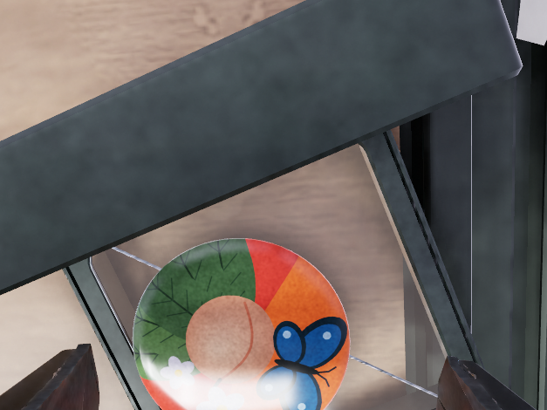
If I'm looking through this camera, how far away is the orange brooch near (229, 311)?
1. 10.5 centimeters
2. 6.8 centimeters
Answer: 1
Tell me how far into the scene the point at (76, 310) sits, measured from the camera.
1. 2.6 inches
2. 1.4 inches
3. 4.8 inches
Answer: 3
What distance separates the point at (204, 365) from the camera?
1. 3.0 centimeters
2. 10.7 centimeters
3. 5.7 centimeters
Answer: 2
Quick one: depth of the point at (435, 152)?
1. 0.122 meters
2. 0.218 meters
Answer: 1
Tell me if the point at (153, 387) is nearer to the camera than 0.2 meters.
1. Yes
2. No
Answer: 1
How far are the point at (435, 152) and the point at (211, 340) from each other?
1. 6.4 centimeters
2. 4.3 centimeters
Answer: 1
